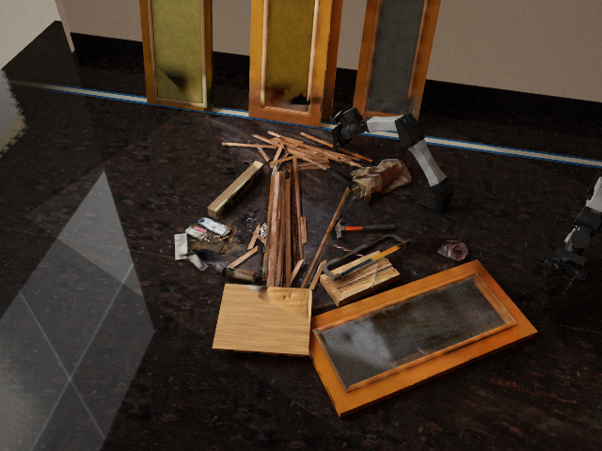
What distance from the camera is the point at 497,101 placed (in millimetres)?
3007

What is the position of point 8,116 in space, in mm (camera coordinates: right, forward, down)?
(-1512, 2877, -567)

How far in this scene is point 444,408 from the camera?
183.3 cm

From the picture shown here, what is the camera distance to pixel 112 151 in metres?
2.699

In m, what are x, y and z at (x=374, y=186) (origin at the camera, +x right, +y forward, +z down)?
(0.330, 2.483, -0.174)

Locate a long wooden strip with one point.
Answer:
(272,255)

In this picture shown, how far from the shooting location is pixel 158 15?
271.8 centimetres

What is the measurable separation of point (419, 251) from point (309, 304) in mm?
560

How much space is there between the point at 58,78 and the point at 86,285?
5.059 ft

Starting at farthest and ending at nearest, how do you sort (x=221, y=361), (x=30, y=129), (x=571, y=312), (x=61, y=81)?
1. (x=61, y=81)
2. (x=30, y=129)
3. (x=571, y=312)
4. (x=221, y=361)

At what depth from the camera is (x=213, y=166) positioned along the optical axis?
2.639 m

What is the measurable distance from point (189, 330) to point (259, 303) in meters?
0.269

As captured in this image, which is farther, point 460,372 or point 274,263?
point 274,263

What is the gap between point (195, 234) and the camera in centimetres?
232.1

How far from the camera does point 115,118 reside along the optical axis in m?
2.882

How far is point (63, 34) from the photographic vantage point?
347.3 cm

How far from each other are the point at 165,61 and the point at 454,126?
153.1 centimetres

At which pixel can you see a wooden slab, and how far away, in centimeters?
(241, 308), 201.6 centimeters

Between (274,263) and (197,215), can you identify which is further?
(197,215)

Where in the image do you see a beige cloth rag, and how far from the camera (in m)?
(394, 177), 2.573 m
